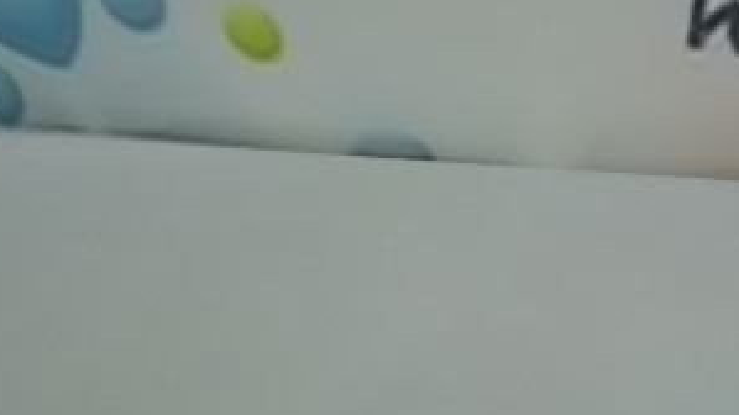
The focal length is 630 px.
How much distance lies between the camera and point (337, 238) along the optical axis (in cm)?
23.0

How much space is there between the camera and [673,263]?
7.54 inches

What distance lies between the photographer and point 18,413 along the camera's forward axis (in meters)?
0.177

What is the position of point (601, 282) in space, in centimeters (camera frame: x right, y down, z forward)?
(7.4, 2.4, 18.8)

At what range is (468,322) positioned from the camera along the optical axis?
0.181 metres

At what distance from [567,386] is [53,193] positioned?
0.713ft

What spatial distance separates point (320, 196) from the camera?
0.258 metres

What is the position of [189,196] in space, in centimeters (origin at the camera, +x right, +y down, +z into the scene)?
(-6.5, -0.2, 26.9)

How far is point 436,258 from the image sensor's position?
0.212 metres

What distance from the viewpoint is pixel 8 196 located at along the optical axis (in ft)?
0.934

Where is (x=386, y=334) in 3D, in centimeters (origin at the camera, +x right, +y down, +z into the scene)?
(0.6, 3.7, 18.2)

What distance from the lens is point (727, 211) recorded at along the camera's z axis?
0.214m

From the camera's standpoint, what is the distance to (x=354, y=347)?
180 millimetres
